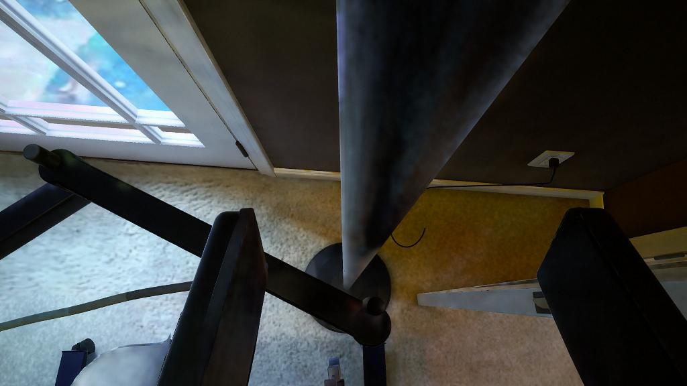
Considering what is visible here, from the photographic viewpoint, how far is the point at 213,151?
128.3cm

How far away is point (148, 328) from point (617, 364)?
149.1 cm

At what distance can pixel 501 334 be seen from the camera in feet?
4.326

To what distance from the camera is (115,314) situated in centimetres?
133.9

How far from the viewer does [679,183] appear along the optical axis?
105.2 cm

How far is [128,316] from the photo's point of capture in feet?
4.388

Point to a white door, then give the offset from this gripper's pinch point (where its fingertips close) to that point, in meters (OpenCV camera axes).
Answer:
(513, 293), offset (0.224, 0.134, 0.485)

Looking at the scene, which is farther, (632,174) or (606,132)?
(632,174)

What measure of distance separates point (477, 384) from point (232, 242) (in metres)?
1.418

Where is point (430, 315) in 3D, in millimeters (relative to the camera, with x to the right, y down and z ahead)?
(282, 400, 1333)

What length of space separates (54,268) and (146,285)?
12.68 inches

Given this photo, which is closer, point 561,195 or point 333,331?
point 333,331

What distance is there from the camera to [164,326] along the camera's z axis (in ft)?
4.363

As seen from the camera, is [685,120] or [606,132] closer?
[685,120]

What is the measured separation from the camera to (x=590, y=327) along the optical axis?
0.226 feet

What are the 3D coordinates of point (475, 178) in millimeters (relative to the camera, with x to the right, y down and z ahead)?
(428, -47, 1335)

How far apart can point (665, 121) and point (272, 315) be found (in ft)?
3.803

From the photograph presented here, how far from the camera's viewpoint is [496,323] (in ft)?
4.353
